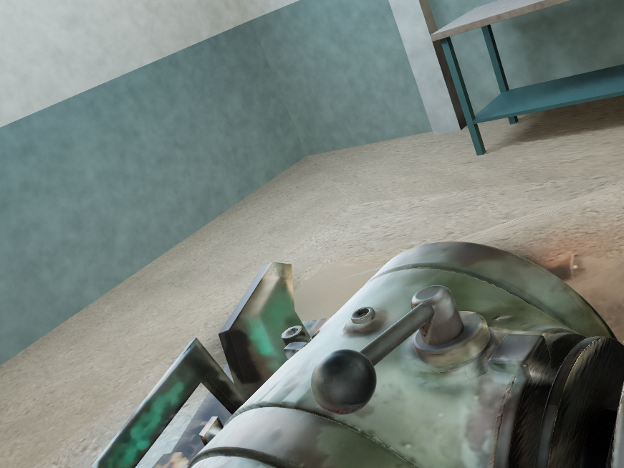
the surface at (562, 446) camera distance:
26.6cm.
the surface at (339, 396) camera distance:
23.0cm.
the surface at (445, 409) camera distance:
28.6cm.
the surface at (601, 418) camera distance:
28.9cm.
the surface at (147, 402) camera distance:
184.7cm.
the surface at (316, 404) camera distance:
29.8cm.
